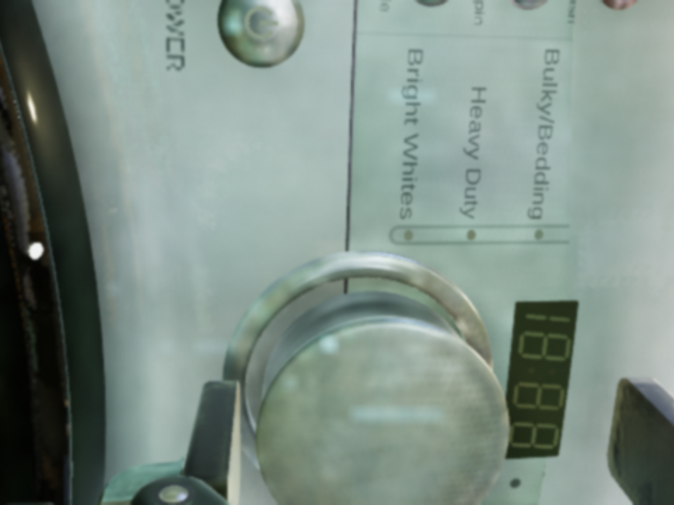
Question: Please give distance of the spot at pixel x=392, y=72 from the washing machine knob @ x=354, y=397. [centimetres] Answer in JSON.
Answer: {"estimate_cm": 6.5}

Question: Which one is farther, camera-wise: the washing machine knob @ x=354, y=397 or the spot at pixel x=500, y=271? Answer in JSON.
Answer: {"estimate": "spot at pixel x=500, y=271"}

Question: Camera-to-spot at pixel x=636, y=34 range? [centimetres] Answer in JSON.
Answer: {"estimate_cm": 16.5}

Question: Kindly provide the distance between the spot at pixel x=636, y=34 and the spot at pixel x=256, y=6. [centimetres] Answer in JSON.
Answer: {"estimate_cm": 7.9}

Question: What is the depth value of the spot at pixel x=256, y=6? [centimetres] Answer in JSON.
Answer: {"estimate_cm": 15.4}

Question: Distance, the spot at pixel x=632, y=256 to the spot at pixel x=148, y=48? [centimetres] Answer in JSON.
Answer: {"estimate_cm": 11.3}

